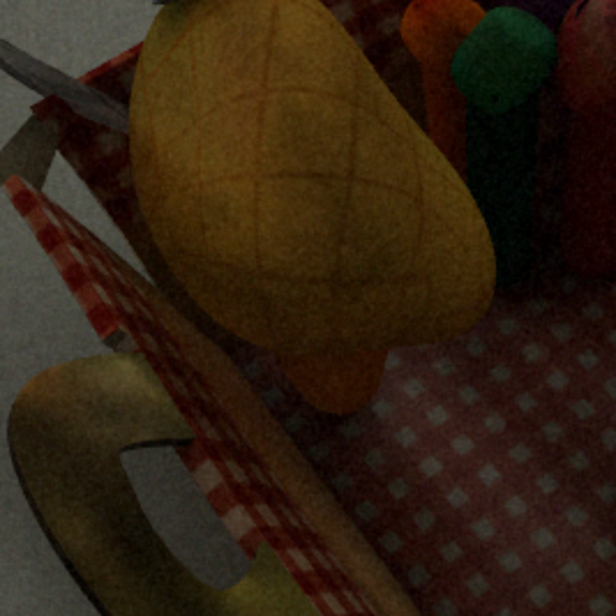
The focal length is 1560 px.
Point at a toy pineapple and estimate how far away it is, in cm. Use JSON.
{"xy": [331, 183], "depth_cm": 29.3}
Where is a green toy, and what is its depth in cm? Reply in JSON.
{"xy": [515, 44], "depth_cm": 34.8}
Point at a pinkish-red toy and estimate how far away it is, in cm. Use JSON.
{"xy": [594, 74], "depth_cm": 34.0}
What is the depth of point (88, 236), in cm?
37.5
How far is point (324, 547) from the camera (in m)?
0.344
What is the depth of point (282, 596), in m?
0.310
